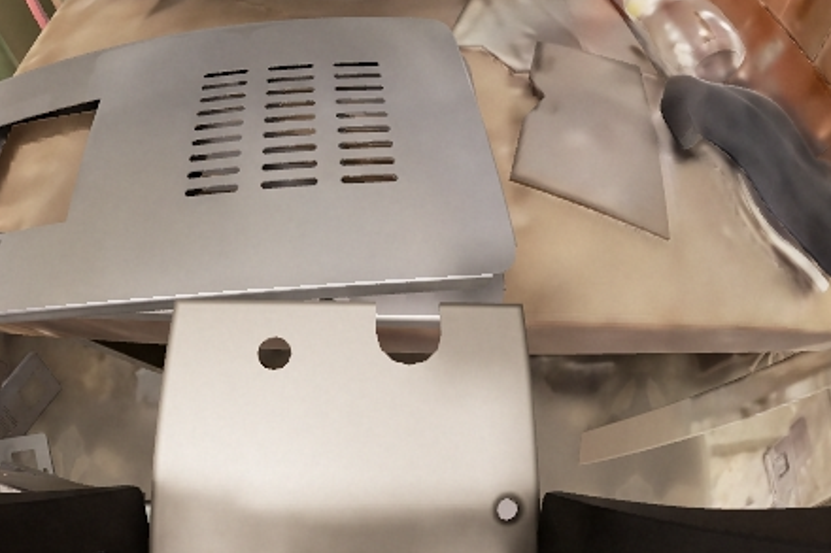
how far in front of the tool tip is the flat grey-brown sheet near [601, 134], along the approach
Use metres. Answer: 0.129 m
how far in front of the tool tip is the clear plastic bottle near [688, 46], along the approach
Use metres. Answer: 0.135 m
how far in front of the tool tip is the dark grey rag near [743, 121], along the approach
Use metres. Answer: 0.115 m
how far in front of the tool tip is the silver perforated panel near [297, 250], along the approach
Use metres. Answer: 0.077 m
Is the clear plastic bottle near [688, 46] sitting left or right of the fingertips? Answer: Right
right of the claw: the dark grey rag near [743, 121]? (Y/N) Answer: Y
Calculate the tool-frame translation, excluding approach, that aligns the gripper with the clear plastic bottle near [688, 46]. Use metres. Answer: Right: 0.195 m / up: 0.182 m
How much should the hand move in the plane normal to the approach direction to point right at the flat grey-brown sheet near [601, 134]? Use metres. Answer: Right: 0.120 m / up: 0.112 m
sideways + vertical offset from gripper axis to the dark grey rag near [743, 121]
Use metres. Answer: Right: 0.213 m / up: 0.132 m
